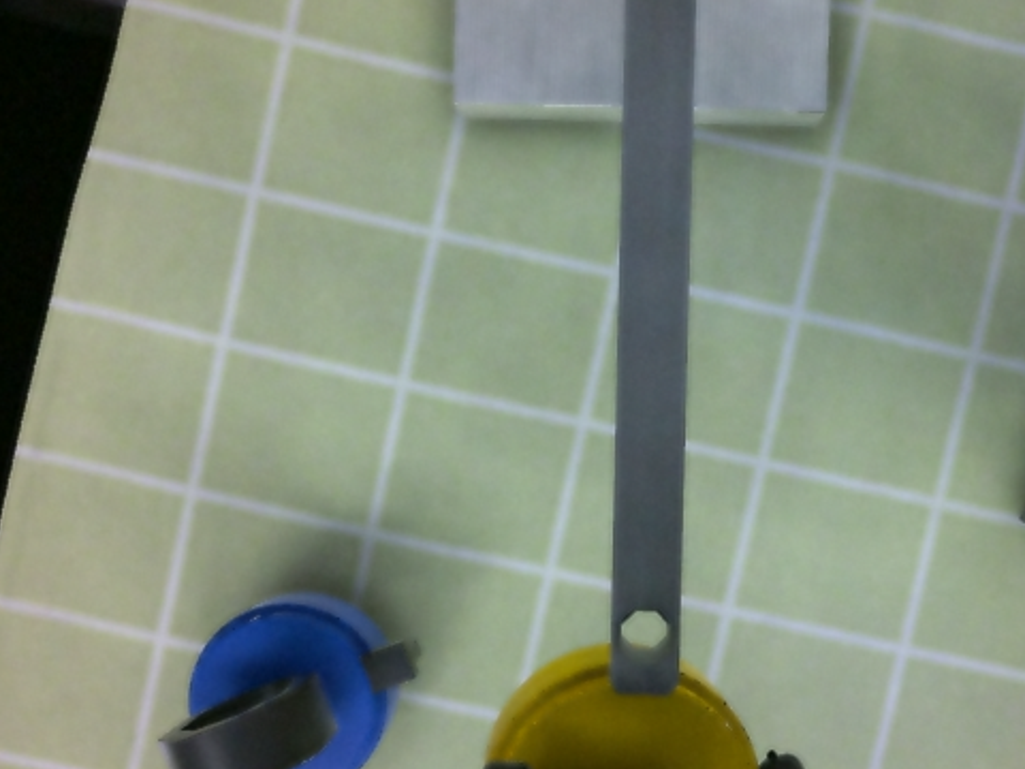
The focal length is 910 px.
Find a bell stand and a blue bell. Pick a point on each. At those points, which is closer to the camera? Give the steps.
Bell stand: at (564, 33), depth ≈ 21.7 cm
Blue bell: at (270, 733), depth ≈ 17.7 cm
Compare the depths: 17.7 < 21.7
Closer to the camera: blue bell
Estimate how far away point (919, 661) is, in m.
0.237
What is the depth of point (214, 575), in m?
0.235
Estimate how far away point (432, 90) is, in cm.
23.1
